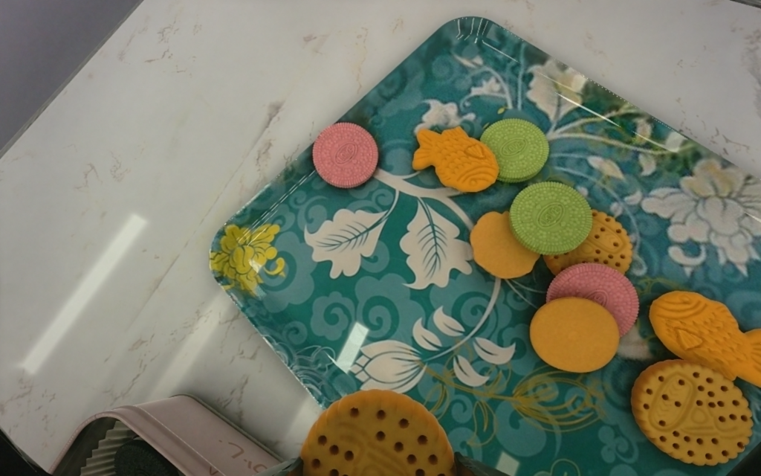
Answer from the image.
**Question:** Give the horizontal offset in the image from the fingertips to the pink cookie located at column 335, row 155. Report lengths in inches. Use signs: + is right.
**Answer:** -1.2

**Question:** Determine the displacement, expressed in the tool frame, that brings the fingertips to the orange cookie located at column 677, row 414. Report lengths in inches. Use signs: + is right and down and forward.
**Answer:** 5.8, 1.5, 2.2

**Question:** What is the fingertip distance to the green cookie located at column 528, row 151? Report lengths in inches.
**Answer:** 7.9

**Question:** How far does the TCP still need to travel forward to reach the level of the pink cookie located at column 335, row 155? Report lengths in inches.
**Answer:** 6.4

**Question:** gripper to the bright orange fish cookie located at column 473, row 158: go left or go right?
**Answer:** right

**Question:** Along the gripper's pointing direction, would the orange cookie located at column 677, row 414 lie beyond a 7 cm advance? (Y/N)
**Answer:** N

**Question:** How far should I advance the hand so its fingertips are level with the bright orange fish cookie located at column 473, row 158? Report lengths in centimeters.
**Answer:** 14.5

